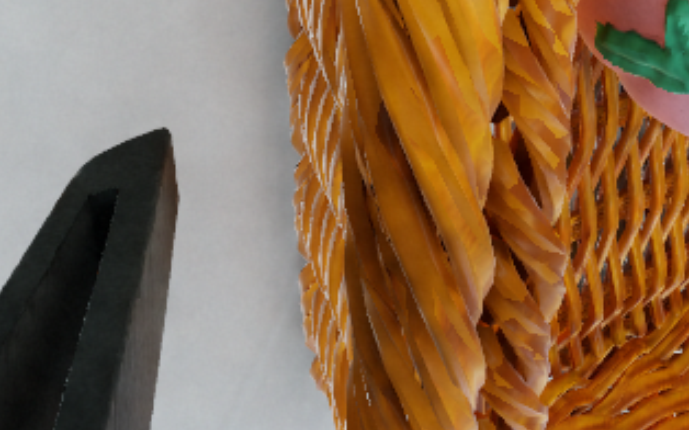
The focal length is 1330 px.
Between the spot at x=172, y=314 and the spot at x=347, y=279, which is further from where the shot was taken? My answer is the spot at x=172, y=314.
At what distance from the camera does the spot at x=34, y=259 appear? I need it in cm. I'd estimate 10.8 cm.
So how far away from us is the spot at x=152, y=44 in this picture? I need it in cm. Depth: 18.0 cm.
